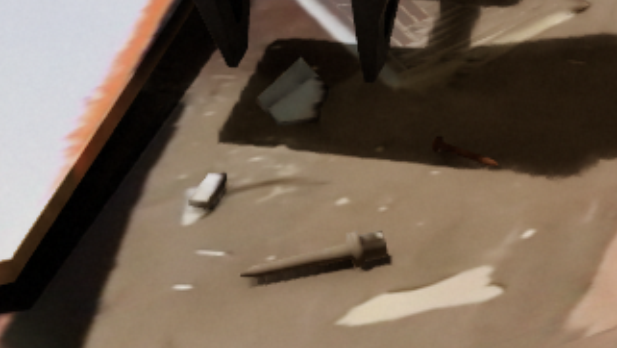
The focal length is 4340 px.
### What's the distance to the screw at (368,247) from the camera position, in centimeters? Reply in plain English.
It's about 140 cm away.

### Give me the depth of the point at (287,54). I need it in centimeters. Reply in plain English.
Looks like 152 cm.

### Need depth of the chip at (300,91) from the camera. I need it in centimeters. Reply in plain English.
It's 150 cm away.

